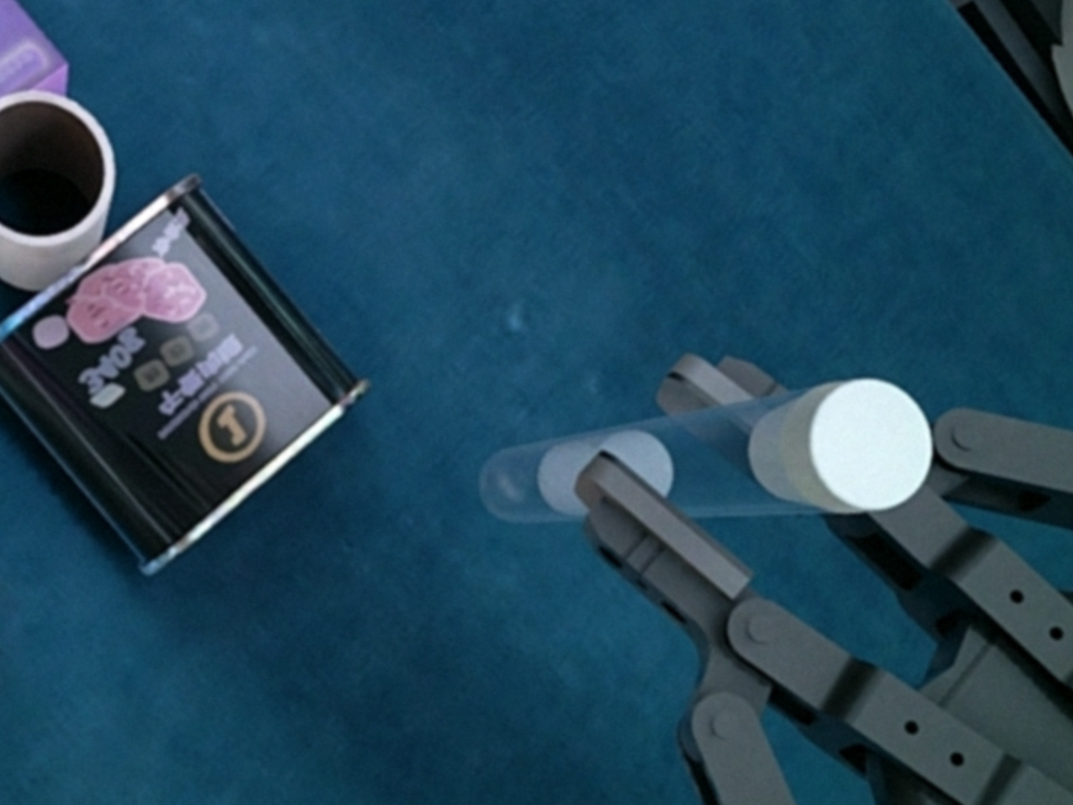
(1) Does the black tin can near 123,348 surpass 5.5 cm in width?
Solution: Yes
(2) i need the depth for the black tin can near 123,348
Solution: About 50.5 cm
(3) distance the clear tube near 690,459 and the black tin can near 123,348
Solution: About 25.5 cm
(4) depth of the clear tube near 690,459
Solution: About 28.6 cm
